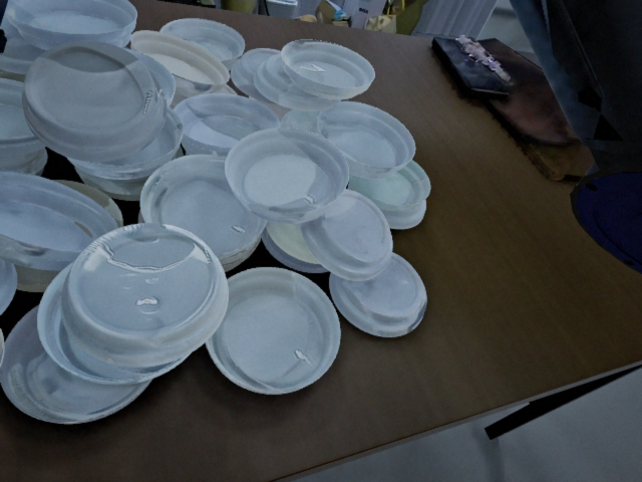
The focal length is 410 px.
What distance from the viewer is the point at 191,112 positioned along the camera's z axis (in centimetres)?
36.3

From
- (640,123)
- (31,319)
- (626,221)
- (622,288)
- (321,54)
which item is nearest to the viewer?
(640,123)

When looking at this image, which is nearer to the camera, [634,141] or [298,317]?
[634,141]

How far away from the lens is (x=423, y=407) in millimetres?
277

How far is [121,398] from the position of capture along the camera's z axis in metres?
0.231

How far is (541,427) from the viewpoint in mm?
1477

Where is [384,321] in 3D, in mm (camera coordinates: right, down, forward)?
(47, 59, 300)

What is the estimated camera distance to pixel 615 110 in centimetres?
8.8

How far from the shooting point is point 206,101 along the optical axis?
0.374 m

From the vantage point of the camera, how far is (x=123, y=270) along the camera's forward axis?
0.225 metres

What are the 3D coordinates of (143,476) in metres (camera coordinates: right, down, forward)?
(-0.092, 0.122, 0.212)

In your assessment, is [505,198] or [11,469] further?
[505,198]

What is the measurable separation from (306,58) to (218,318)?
0.256 meters

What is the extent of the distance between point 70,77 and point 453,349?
0.331 meters

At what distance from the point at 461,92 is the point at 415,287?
41.2 centimetres

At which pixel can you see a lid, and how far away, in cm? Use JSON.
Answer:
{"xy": [289, 158], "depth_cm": 32.5}

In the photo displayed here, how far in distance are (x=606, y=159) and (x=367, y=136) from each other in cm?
27.0

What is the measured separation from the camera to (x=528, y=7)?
82mm
